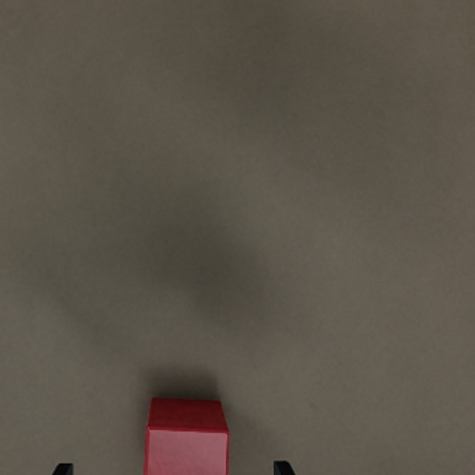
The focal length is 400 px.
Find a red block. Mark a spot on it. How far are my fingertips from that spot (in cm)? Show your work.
Where the fingertips would meet: pixel (173, 467), depth ~ 18.4 cm
Red block: pixel (197, 469), depth ~ 23.4 cm
Ahead = object depth - fingertip depth = 23.4 - 18.4 = 5.0 cm
Right of the fingertips ~ 1.3 cm
Down from the fingertips ~ 3.2 cm
Distance = sqrt(ahead**2 + right**2 + down**2) = sqrt(5.0**2 + 1.3**2 + 3.2**2) = 6.1 cm
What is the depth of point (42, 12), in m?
0.306
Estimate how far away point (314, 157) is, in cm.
29.9
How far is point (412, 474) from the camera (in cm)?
28.2
